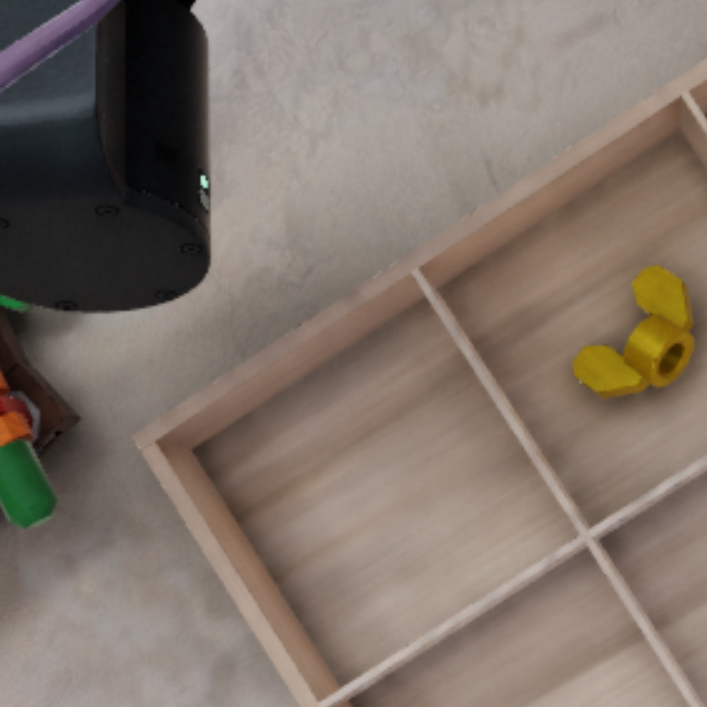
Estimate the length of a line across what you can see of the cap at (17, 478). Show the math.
True span ≈ 3.0 cm
Edges: (1, 446), (39, 523)
Span in pixels = √((39 − 1)² + (523 − 446)²) = 86 px
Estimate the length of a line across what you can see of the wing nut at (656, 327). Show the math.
True span ≈ 4.9 cm
Edges: (603, 398), (686, 288)
Span in pixels = √((686 − 603)² + (398 − 288)²) = 138 px
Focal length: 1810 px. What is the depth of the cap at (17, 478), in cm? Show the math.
Depth = focal length × true span / span in pixels = 1810 × 3.0 / 86 = 63.1 cm
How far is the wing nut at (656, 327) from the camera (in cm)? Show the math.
Depth = focal length × true span / span in pixels = 1810 × 4.9 / 138 = 64.3 cm
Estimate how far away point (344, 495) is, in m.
0.666
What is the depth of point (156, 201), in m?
0.394
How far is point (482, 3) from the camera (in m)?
0.669
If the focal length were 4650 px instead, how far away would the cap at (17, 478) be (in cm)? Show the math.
Depth = focal length × true span / span in pixels = 4650 × 3.0 / 86 = 162.2 cm
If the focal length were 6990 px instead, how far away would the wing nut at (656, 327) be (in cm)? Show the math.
Depth = focal length × true span / span in pixels = 6990 × 4.9 / 138 = 248.2 cm
